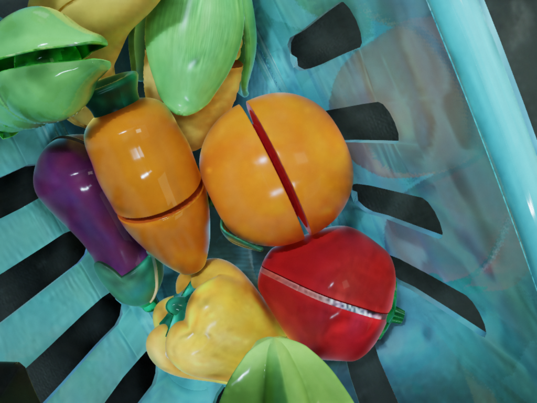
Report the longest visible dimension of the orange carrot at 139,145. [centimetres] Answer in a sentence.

In the real world, the longest dimension of the orange carrot at 139,145 is about 5.3 centimeters.

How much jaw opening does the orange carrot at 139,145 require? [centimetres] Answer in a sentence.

From the image, the width of the orange carrot at 139,145 is estimated at 3.2 centimeters.

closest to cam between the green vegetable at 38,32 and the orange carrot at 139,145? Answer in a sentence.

Looking at the green vegetable at 38,32 and the orange carrot at 139,145, what sits nearer the lens is the green vegetable.

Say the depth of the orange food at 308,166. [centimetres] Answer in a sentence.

In this image, the depth of the orange food at 308,166 is roughly 19.2 centimeters.

